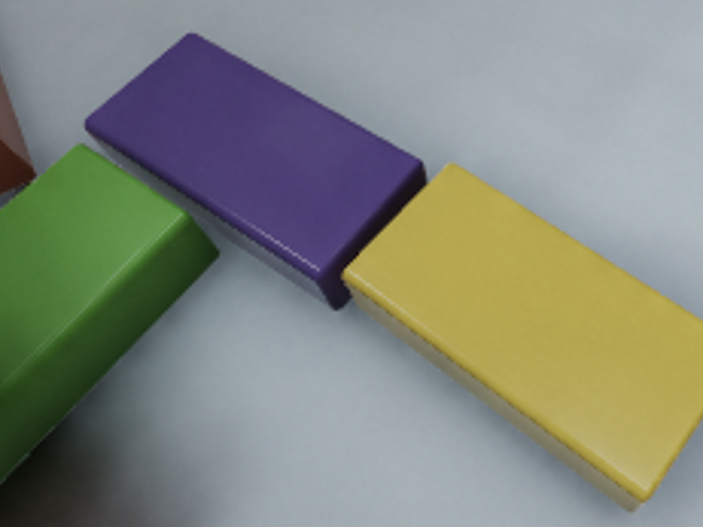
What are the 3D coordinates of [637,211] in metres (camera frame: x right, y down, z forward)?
(0.058, -0.010, 0.122)

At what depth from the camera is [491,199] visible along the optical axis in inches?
4.48

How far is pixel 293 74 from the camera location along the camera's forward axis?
159mm

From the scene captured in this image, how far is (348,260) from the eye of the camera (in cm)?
11.9

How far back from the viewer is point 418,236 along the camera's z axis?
4.48 inches

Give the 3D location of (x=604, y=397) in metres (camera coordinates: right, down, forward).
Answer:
(0.039, 0.020, 0.093)

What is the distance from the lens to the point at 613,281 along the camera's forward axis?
0.331 feet

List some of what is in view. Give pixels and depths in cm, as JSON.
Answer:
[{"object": "green short block", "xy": [47, 324], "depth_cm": 12.2}, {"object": "pale yellow short block", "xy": [454, 281], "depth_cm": 10.8}]

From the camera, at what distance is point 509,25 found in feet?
0.500

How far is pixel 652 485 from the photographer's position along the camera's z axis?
8.5 cm

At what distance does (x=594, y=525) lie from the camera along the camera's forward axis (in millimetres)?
98
